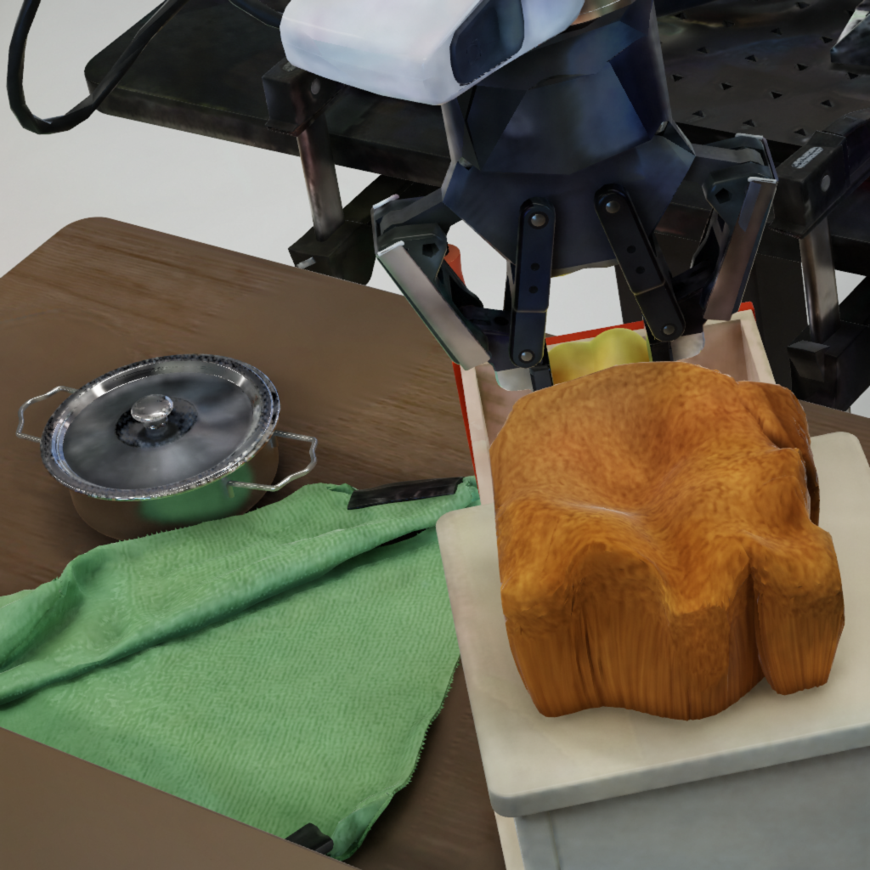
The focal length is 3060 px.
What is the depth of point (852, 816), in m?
0.966
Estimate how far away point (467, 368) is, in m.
1.062
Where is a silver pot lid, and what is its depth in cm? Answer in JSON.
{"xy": [115, 432], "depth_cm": 126.2}
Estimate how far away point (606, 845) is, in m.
0.960
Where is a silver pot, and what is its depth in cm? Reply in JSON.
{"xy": [236, 496], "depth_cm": 124.5}
